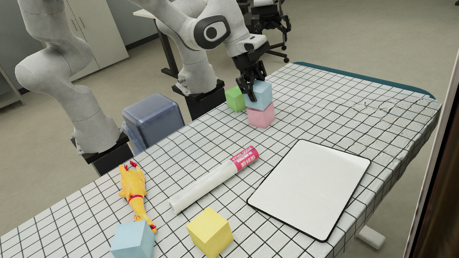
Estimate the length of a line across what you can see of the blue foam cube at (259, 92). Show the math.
Real span ≈ 9.8 cm
Edge pixels: (255, 108), (262, 81)
Apparent span = √((262 − 255)² + (108 − 81)²) = 28 px
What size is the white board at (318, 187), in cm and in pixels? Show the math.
Real span ≈ 22.8 cm
Edge pixels: (277, 164), (348, 204)
Apparent span = √((348 − 277)² + (204 − 164)²) = 81 px
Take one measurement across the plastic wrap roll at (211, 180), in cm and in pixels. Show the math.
Real span ≈ 30.0 cm
Edge pixels: (171, 207), (257, 150)
Apparent span = √((257 − 171)² + (207 − 150)²) = 103 px
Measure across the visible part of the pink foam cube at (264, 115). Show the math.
Real span ≈ 9.8 cm
Edge pixels: (248, 119), (274, 114)
Apparent span = √((274 − 248)² + (119 − 114)²) = 26 px
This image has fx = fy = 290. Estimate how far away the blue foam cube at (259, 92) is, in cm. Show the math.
Distance from the camera = focal length × real span ÷ apparent span = 290 × 9.8 ÷ 28 = 101.5 cm
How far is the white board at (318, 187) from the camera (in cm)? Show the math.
Distance from the camera = focal length × real span ÷ apparent span = 290 × 22.8 ÷ 81 = 81.6 cm
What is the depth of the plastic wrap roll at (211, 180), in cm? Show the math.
Distance from the camera = focal length × real span ÷ apparent span = 290 × 30.0 ÷ 103 = 84.5 cm
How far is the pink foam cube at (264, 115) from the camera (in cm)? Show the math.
Distance from the camera = focal length × real span ÷ apparent span = 290 × 9.8 ÷ 26 = 109.3 cm
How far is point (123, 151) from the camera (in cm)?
113.9
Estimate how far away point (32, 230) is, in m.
0.86
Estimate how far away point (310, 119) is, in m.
1.03
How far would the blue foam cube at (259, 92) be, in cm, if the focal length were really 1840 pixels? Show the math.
Distance from the camera = focal length × real span ÷ apparent span = 1840 × 9.8 ÷ 28 = 644.0 cm
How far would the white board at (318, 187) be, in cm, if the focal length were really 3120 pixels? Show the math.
Distance from the camera = focal length × real span ÷ apparent span = 3120 × 22.8 ÷ 81 = 878.2 cm
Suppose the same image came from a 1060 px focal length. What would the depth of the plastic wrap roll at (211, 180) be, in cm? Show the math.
Distance from the camera = focal length × real span ÷ apparent span = 1060 × 30.0 ÷ 103 = 308.7 cm
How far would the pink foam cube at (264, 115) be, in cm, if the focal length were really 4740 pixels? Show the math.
Distance from the camera = focal length × real span ÷ apparent span = 4740 × 9.8 ÷ 26 = 1786.6 cm
